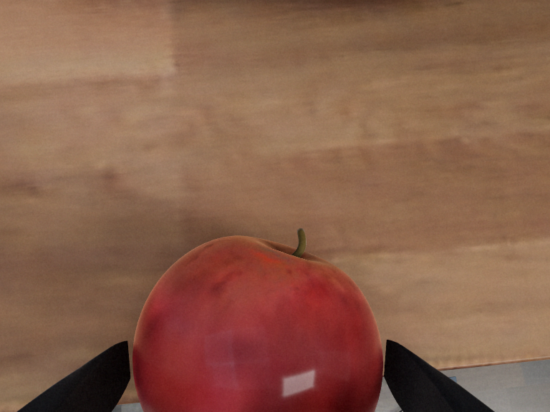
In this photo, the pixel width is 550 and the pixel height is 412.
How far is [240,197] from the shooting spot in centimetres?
21.0

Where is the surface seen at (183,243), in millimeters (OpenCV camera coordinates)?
(-41, 17, 202)

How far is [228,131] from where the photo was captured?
0.220m

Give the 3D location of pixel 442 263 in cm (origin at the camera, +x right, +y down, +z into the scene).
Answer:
(7.4, 2.5, 20.2)

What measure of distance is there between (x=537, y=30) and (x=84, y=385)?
0.266 meters

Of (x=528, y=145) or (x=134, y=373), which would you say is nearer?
(x=134, y=373)

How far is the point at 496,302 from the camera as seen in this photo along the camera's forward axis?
19.8 centimetres

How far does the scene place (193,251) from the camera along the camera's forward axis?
14.3 centimetres

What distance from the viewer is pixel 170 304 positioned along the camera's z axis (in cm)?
12.4

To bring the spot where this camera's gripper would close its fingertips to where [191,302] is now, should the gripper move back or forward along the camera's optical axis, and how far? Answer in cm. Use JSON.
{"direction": "back", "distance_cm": 3.5}

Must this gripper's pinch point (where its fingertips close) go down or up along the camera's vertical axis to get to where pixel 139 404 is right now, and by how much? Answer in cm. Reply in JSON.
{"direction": "down", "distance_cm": 39.5}

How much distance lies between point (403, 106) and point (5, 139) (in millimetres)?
195

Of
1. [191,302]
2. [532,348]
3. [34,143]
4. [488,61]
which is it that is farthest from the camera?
[488,61]

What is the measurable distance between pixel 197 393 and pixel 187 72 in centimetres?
16.7

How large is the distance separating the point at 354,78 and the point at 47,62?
0.157 m

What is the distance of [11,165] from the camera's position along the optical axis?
0.212 metres

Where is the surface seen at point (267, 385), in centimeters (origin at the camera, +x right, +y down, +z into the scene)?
(-0.2, 4.4, 11.0)

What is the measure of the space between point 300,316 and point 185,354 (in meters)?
0.031

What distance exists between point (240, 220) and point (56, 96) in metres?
0.113

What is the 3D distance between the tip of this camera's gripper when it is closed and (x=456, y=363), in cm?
8.8

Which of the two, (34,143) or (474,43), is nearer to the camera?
(34,143)

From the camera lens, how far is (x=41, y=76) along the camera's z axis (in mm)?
228

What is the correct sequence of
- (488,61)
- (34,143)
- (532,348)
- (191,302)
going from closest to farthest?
(191,302) → (532,348) → (34,143) → (488,61)

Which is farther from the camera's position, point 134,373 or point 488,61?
point 488,61

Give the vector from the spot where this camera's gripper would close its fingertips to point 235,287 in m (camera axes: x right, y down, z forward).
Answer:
(-0.005, -0.031, -0.035)

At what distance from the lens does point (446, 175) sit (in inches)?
8.50

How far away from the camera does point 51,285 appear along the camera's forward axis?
195 millimetres
